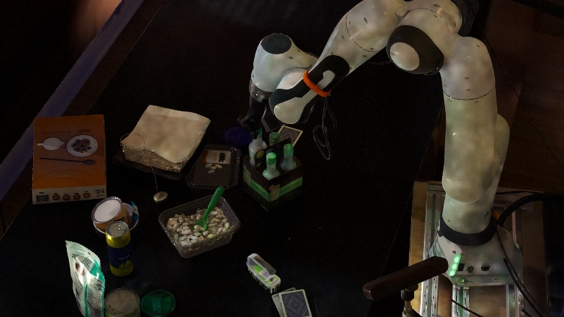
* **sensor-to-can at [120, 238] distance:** 9.0ft.
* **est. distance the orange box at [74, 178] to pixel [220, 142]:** 1.4ft.
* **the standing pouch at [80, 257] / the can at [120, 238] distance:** 0.4ft.
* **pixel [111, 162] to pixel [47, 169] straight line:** 0.6ft.
